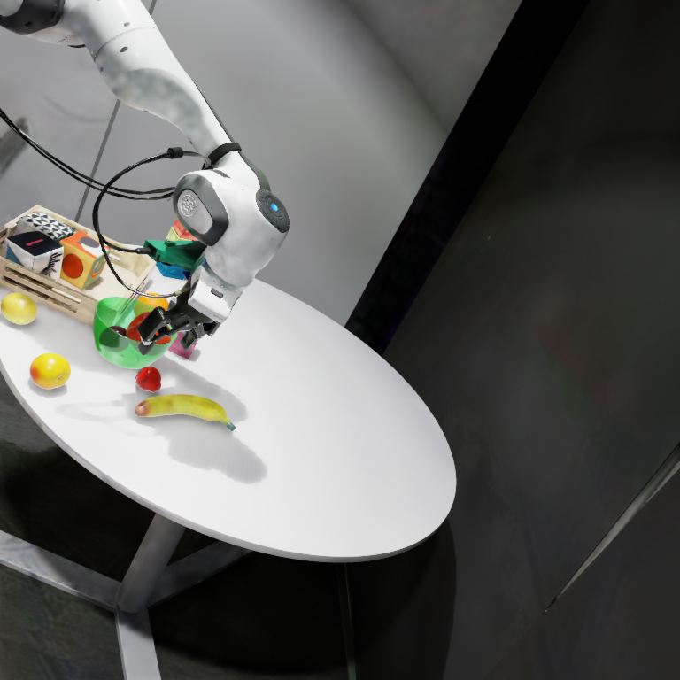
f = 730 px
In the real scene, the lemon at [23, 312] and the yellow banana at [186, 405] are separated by 1.1 feet, point to point.
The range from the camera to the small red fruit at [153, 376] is 4.2 feet.
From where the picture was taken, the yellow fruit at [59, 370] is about 3.8 feet away.
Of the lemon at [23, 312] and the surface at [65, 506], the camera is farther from the surface at [65, 506].
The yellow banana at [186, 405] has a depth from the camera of 4.2 feet.
